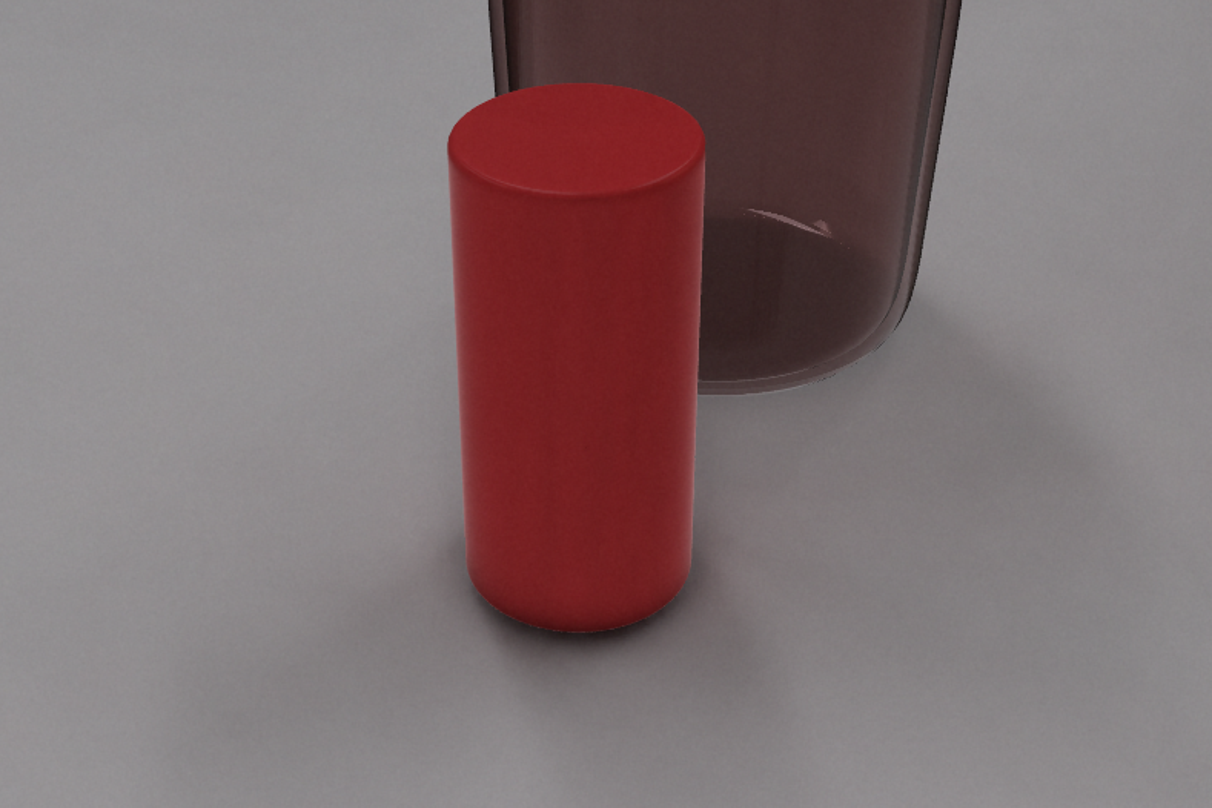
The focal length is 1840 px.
estimated width of the red cylindrical block at (573, 378) = 3 centimeters
object length the red cylindrical block at (573, 378) = 6 centimeters
